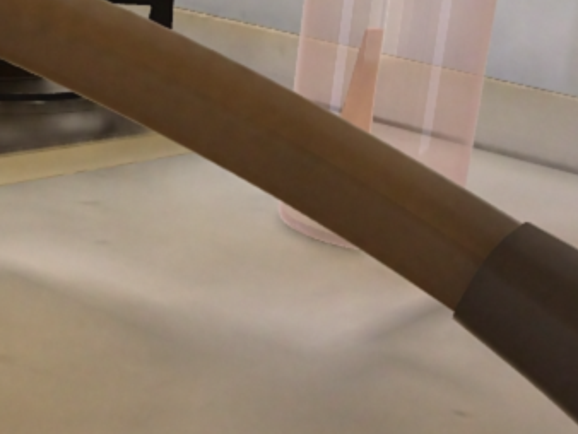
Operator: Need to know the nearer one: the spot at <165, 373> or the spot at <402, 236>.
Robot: the spot at <402, 236>
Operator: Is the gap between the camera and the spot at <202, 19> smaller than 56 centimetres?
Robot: no
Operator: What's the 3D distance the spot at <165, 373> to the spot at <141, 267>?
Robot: 10.8 centimetres
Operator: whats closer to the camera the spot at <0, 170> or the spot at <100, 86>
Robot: the spot at <100, 86>
